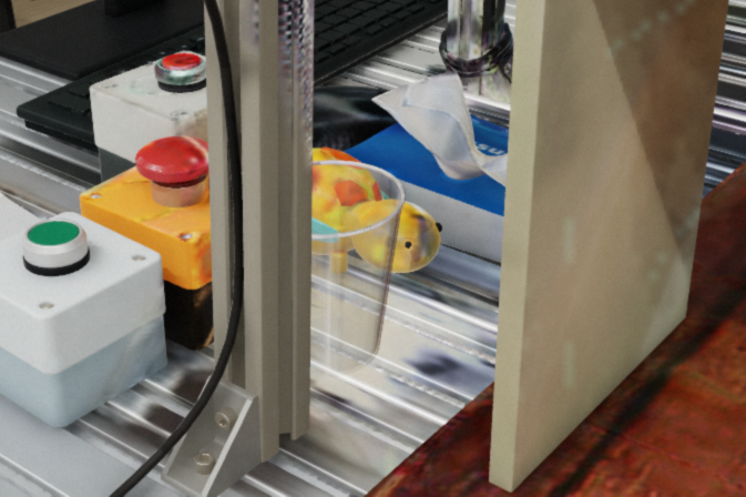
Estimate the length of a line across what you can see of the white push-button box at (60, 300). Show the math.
Real size: about 8.8 cm
Edges: (26, 229), (108, 401)
Size in pixels = sqrt((108 - 26)^2 + (401 - 229)^2) = 191 px
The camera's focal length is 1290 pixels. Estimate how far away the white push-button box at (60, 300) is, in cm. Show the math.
Depth = focal length * real size / size in pixels = 1290 * 8.8 / 191 = 59.4 cm
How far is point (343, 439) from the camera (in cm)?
57.9
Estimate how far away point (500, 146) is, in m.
0.76
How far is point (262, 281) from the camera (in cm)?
52.4
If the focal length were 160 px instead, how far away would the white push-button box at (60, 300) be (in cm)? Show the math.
Depth = focal length * real size / size in pixels = 160 * 8.8 / 191 = 7.4 cm
